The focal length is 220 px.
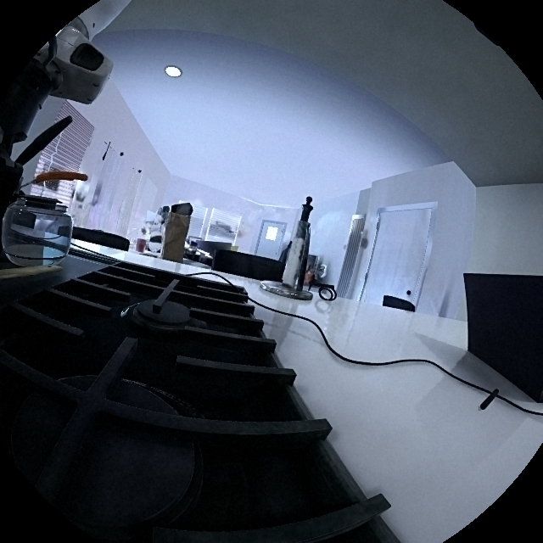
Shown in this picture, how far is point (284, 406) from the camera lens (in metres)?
0.149

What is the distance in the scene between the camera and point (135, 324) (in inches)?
9.56

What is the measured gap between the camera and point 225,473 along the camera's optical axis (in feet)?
0.298

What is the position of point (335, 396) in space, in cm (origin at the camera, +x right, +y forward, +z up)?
(6.1, 18.1, -11.9)

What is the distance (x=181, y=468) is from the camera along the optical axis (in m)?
0.072

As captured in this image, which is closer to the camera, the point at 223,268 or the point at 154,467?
the point at 154,467

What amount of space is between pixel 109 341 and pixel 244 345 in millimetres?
157

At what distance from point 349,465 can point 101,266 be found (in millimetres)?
420

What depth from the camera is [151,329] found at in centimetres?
24.5

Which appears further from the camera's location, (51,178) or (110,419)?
(51,178)

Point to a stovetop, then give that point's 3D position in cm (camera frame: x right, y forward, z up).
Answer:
(282,438), at (0.6, 9.3, -8.7)

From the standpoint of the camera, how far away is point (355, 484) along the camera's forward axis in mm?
69

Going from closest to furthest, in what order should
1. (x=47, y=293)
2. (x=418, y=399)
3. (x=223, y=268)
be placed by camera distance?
(x=47, y=293), (x=418, y=399), (x=223, y=268)

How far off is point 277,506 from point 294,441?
1.89 inches

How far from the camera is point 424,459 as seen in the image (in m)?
0.092

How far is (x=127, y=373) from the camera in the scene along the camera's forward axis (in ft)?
0.522

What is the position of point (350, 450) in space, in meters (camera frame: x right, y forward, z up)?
(0.055, 0.111, -0.123)

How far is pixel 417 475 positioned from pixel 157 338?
0.957 feet
